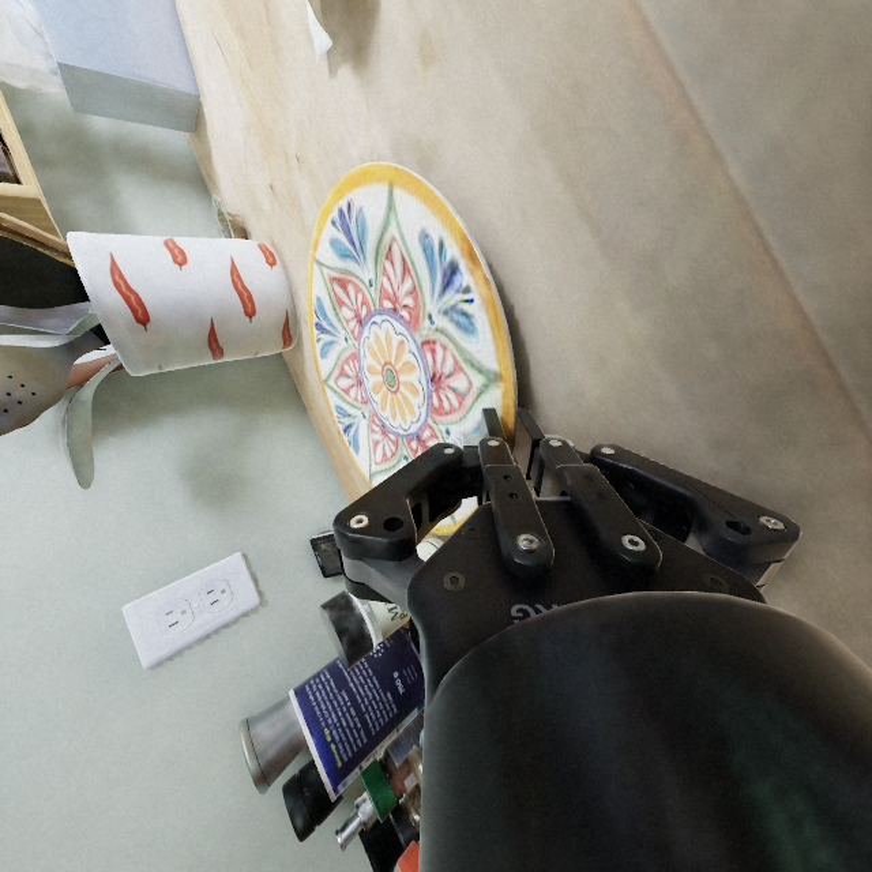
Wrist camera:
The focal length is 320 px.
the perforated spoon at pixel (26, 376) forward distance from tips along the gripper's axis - 9.3 centimetres.
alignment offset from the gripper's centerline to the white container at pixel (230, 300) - Left: 25.9 centimetres, then up: 4.5 centimetres.
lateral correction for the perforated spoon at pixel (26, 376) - Left: 37.3 centimetres.
